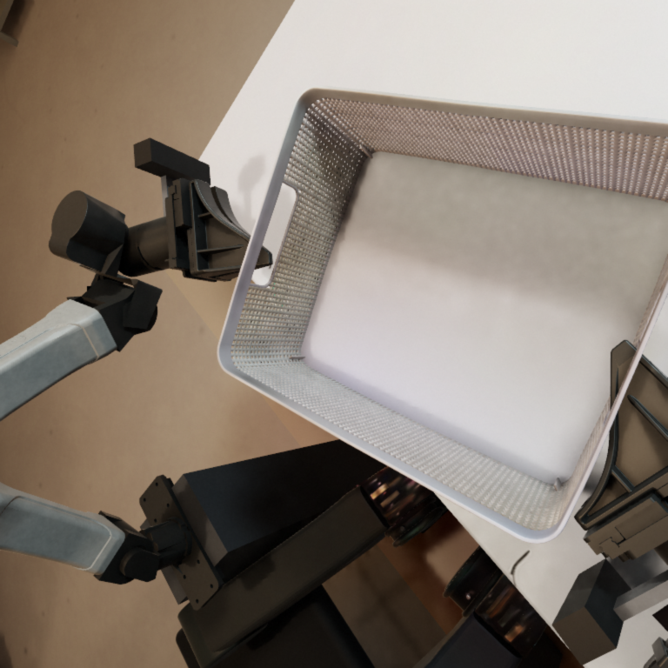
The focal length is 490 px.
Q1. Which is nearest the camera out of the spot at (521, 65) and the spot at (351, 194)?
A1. spot at (521, 65)

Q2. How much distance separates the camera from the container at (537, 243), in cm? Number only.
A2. 44.8

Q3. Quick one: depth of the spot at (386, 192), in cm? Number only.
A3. 53.4

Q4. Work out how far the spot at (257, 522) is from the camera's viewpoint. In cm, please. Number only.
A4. 79.6

